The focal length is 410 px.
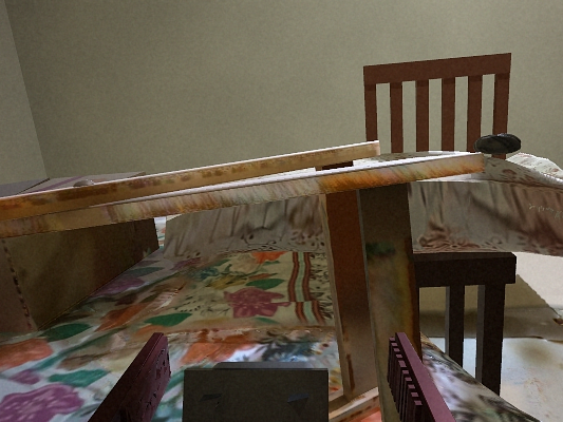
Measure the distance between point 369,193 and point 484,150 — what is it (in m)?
0.466

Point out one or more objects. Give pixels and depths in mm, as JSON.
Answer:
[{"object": "brown wooden folding stand", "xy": [381, 216], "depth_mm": 325}, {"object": "chair", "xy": [420, 69], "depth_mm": 1773}]

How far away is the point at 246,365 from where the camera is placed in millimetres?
90

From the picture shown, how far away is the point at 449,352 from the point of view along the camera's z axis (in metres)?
1.007

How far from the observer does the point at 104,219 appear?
1.022ft

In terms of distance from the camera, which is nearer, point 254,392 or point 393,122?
point 254,392

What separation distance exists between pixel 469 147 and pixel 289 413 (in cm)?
198.6

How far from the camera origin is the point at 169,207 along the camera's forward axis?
1.019 ft

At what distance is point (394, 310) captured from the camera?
0.338 metres

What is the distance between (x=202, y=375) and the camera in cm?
7.8

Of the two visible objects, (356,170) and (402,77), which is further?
(402,77)

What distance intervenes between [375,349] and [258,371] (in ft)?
0.978

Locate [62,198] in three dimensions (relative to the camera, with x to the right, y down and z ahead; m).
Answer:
(-0.157, -0.009, 0.304)

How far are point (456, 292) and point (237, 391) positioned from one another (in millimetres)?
996

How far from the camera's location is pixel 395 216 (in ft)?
1.068

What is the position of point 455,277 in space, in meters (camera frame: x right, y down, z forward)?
(0.305, 0.117, 0.711)

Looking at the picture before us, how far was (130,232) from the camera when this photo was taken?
3.366 ft

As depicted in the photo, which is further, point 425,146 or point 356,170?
point 425,146
